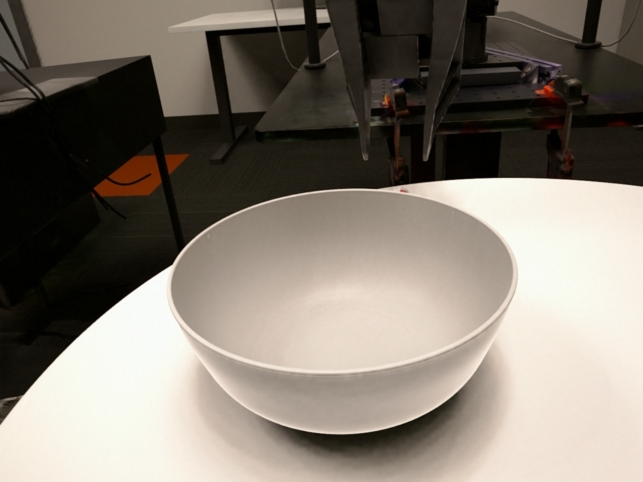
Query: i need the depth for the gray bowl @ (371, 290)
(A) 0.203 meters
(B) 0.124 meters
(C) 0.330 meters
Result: (C) 0.330 meters
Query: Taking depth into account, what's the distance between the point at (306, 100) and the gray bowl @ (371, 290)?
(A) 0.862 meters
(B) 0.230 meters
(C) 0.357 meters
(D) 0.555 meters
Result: (D) 0.555 meters
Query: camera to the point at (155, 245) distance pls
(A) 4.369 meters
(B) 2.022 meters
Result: (B) 2.022 meters
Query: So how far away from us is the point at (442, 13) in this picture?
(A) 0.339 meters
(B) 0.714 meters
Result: (A) 0.339 meters
